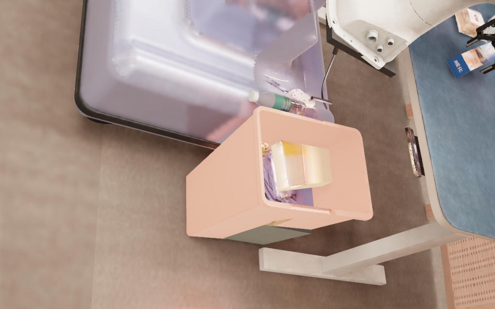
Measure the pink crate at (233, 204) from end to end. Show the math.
Physical size ≈ 53.9 cm
Edge pixels: (186, 186), (365, 160)
Size in the image = √((365 − 186)² + (186 − 160)²) = 181 px
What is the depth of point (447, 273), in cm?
231.5
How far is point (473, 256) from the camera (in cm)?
225.1
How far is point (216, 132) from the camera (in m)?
1.617
